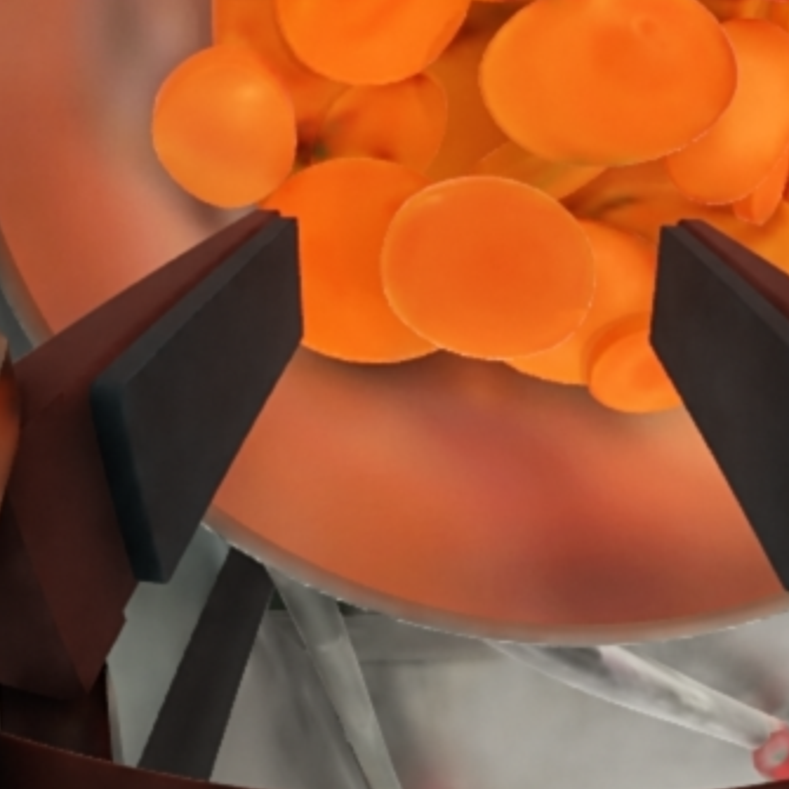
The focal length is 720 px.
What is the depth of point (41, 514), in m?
0.041
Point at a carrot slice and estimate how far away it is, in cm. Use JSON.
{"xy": [443, 260], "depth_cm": 12.6}
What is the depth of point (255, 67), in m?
0.114
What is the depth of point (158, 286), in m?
0.068
